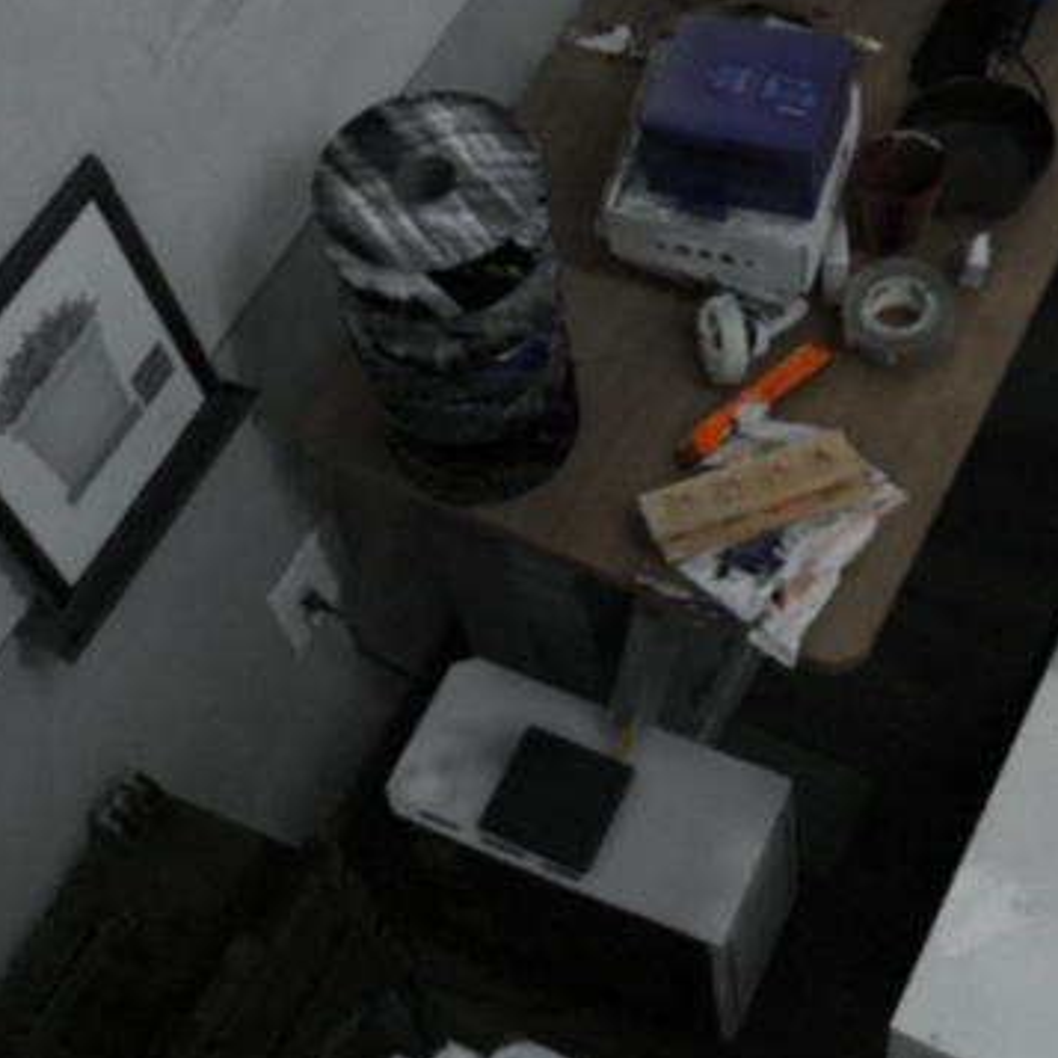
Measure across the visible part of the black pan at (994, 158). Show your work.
True size ≈ 14.5 cm
Opposite edges: (950, 80), (1047, 168)
Apparent size = √((1047 − 950)² + (168 − 80)²) = 131 px
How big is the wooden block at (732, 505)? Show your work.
True size ≈ 21.6 cm
Opposite edges: (650, 533), (859, 463)
Apparent size = √((859 − 650)² + (533 − 463)²) = 220 px
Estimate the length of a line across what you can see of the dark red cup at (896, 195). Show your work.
True size ≈ 7.3 cm
Opposite edges: (863, 195), (935, 195)
Apparent size = 935 − 863 = 72 px
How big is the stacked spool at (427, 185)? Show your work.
True size ≈ 20.7 cm
Opposite edges: (405, 95), (460, 313)
Apparent size = √((460 − 405)² + (313 − 95)²) = 225 px
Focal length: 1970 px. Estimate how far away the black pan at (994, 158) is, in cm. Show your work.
Distance from the camera = focal length × true size ÷ apparent size = 1970 × 14.5 ÷ 131 = 218.1 cm
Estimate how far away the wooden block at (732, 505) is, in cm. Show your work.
Distance from the camera = focal length × true size ÷ apparent size = 1970 × 21.6 ÷ 220 = 193.4 cm
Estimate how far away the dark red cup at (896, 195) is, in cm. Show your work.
Distance from the camera = focal length × true size ÷ apparent size = 1970 × 7.3 ÷ 72 = 199.7 cm
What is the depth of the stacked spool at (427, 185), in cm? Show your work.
Distance from the camera = focal length × true size ÷ apparent size = 1970 × 20.7 ÷ 225 = 181.2 cm
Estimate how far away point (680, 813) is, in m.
2.196
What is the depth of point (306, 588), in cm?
223.9
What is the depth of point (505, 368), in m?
1.833
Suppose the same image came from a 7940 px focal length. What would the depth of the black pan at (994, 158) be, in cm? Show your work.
Distance from the camera = focal length × true size ÷ apparent size = 7940 × 14.5 ÷ 131 = 878.9 cm
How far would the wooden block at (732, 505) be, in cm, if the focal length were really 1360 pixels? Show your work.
Distance from the camera = focal length × true size ÷ apparent size = 1360 × 21.6 ÷ 220 = 133.5 cm
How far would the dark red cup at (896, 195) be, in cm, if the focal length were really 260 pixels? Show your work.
Distance from the camera = focal length × true size ÷ apparent size = 260 × 7.3 ÷ 72 = 26.4 cm
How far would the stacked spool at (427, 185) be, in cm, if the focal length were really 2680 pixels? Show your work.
Distance from the camera = focal length × true size ÷ apparent size = 2680 × 20.7 ÷ 225 = 246.6 cm
